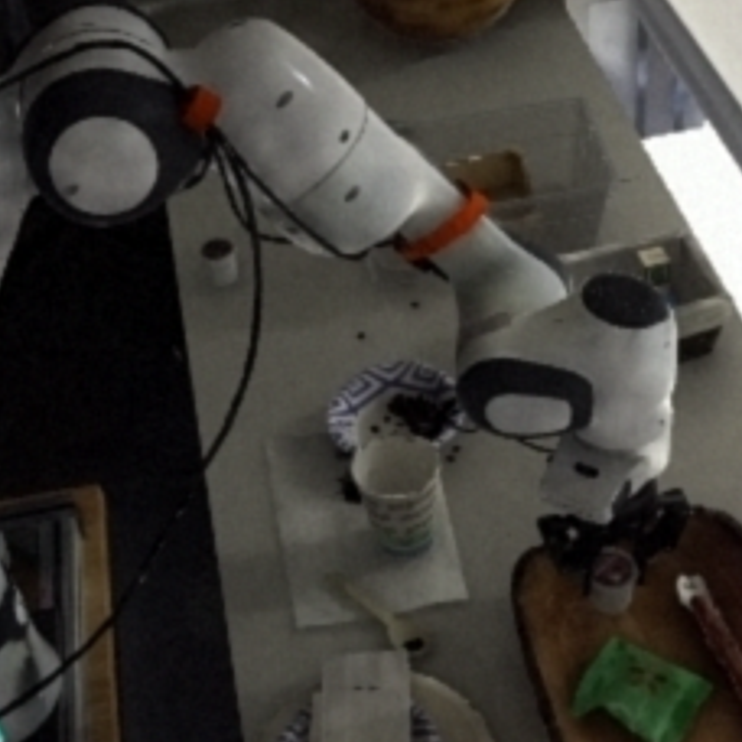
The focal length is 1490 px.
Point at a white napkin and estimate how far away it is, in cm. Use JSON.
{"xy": [307, 467], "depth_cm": 162.9}
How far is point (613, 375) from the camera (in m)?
1.16
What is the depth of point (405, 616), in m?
1.47
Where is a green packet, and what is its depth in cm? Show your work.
Position in the image: (665, 711)
Edges: (585, 673), (689, 722)
Size in pixels = sqrt((689 - 585)^2 + (722 - 673)^2) = 115 px
True size: about 10.4 cm
Depth = focal length * true size / size in pixels = 1490 * 10.4 / 115 = 134.7 cm
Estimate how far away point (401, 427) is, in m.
1.66
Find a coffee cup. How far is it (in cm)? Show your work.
Position in the image: (411, 519)
Edges: (395, 433), (395, 558)
Size in pixels = 558 - 433 = 125 px
True size: about 12.8 cm
Depth = focal length * true size / size in pixels = 1490 * 12.8 / 125 = 152.6 cm
